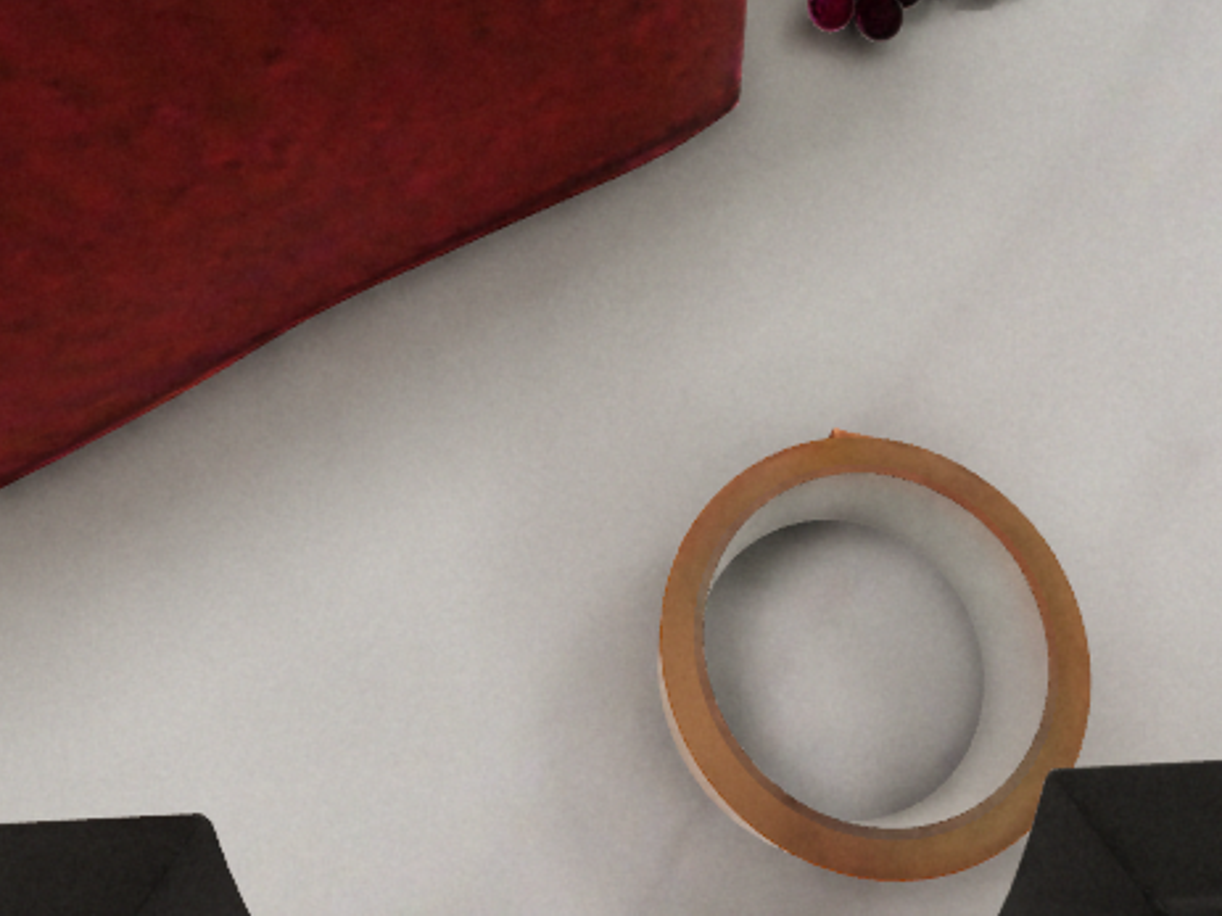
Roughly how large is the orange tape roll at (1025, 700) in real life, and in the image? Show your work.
Physical size: about 9.4 cm
Opposite edges: (675, 559), (1076, 760)
Apparent size = sqrt((1076 - 675)^2 + (760 - 559)^2) = 449 px
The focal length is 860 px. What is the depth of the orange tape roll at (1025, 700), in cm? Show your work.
Depth = focal length * physical size / apparent size = 860 * 9.4 / 449 = 18.0 cm
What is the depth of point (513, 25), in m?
0.209
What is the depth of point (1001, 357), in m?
0.262
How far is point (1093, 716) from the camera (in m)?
0.221
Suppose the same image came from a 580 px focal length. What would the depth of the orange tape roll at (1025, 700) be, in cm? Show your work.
Depth = focal length * physical size / apparent size = 580 * 9.4 / 449 = 12.1 cm
